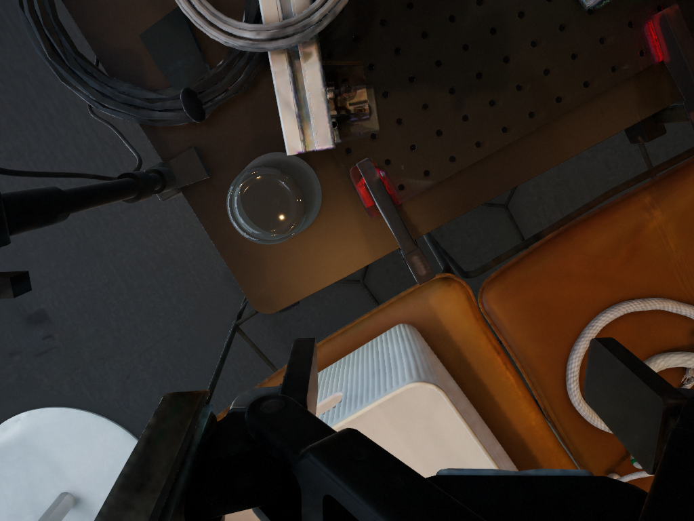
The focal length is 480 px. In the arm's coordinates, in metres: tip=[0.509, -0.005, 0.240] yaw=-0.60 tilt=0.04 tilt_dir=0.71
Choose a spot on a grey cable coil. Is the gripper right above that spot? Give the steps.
Grey cable coil: pixel (261, 39)
Spot straight below the gripper: (383, 220)
Offset right in the picture ≈ -0.095 m
Offset up in the picture ≈ 0.143 m
Picture right, in the arm's axes = (cos(yaw), sin(yaw)) = (cos(-0.60), sin(-0.60)) = (0.825, -0.565)
Picture up, in the arm's axes = (-sin(yaw), cos(yaw)) = (0.565, 0.825)
Move = offset right * picture right + offset up * picture up = -0.095 * (0.825, -0.565) + 0.143 * (0.565, 0.825) = (0.002, 0.172) m
New position = tip + move = (0.509, -0.005) + (0.002, 0.172) = (0.511, 0.167) m
Length of the move = sqrt(0.002^2 + 0.172^2) = 0.172 m
Lined up (within 0.02 m)? 0.172 >= 0.02, so no
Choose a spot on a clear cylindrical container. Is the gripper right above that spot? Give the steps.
Clear cylindrical container: pixel (262, 205)
Spot straight below the gripper: (383, 220)
Offset right in the picture ≈ -0.097 m
Offset up in the picture ≈ 0.023 m
Picture right, in the arm's axes = (cos(yaw), sin(yaw)) = (cos(-0.60), sin(-0.60)) = (0.825, -0.565)
Picture up, in the arm's axes = (-sin(yaw), cos(yaw)) = (0.565, 0.825)
Move = offset right * picture right + offset up * picture up = -0.097 * (0.825, -0.565) + 0.023 * (0.565, 0.825) = (-0.067, 0.074) m
New position = tip + move = (0.509, -0.005) + (-0.067, 0.074) = (0.442, 0.069) m
Length of the move = sqrt((-0.067)^2 + 0.074^2) = 0.100 m
Lined up (within 0.02 m)? 0.100 >= 0.02, so no
